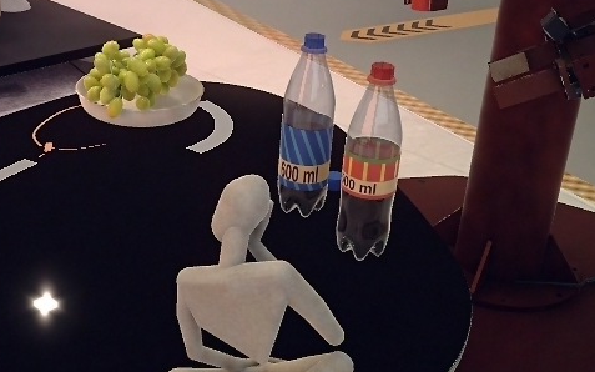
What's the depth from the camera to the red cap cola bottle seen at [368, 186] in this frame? around 0.99 m
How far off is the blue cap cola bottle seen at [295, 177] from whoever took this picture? around 1.10 m
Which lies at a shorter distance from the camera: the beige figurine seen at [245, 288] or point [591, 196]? the beige figurine seen at [245, 288]
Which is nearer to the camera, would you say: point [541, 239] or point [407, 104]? point [541, 239]
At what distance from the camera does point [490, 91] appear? around 1.20 m
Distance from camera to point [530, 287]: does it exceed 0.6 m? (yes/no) yes
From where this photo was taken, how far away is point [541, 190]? around 1.22 m
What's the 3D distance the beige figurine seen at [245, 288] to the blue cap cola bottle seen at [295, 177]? around 0.43 m
